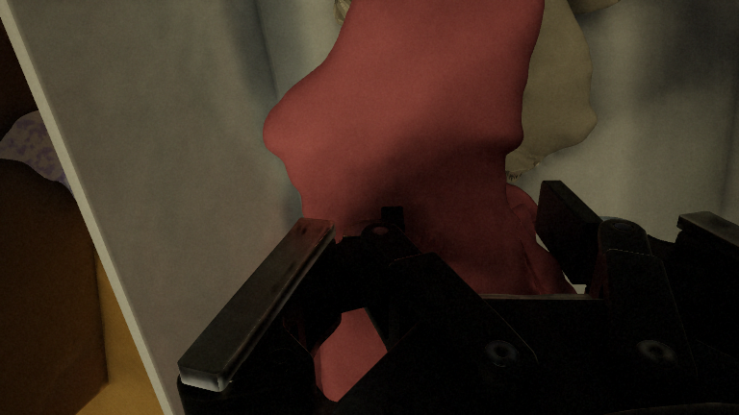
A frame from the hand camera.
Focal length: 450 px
| point-to-point distance the surface at (712,228)–the surface at (475,368) (inches) | 3 |
| lens-to-surface at (215,305) distance (inches) | 10 |
| the surface at (555,10) z-depth (inches) | 8 |
| the surface at (215,305)–the surface at (555,10) distance (inches) | 9 |
| the surface at (557,403) z-depth (inches) | 3 |
| deeper object, the surface at (475,368) vs the surface at (712,228) | surface at (712,228) |
| depth reading for the surface at (684,167) (inches) | 10 |
| the surface at (151,57) range from camera (inches) | 8 |
